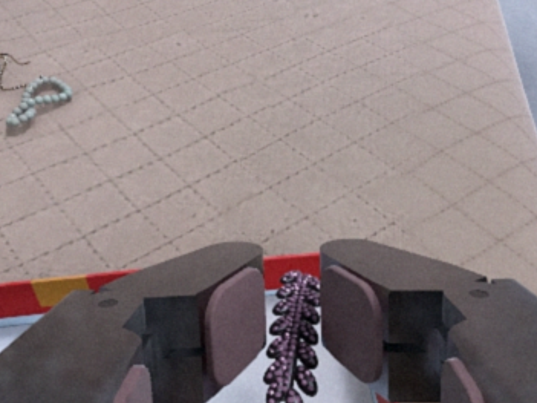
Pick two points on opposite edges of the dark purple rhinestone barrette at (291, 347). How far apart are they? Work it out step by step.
Real size ~ 1.5 cm
Endpoints: (267, 347), (311, 348)
Size in pixels = sqrt((311 - 267)**2 + (348 - 347)**2) = 44 px
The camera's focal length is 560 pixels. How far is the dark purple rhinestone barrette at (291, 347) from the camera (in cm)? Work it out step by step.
Distance from the camera = focal length * real size / size in pixels = 560 * 1.5 / 44 = 19.1 cm
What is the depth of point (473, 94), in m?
0.416
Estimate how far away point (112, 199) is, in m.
0.340
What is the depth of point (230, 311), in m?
0.159
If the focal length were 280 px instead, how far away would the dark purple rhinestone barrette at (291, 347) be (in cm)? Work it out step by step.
Distance from the camera = focal length * real size / size in pixels = 280 * 1.5 / 44 = 9.5 cm
